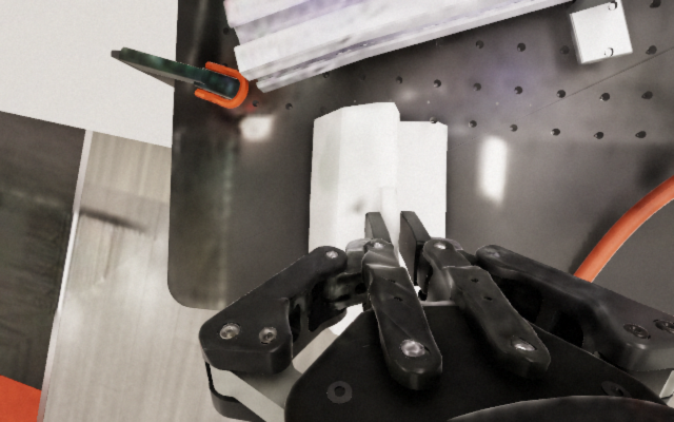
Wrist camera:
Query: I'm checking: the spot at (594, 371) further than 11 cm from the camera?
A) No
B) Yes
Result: A
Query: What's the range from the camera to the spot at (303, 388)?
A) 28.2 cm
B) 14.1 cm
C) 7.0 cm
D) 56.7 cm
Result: C
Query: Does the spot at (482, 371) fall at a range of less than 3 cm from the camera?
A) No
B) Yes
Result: A
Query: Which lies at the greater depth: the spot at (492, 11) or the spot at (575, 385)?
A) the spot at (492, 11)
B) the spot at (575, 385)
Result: A
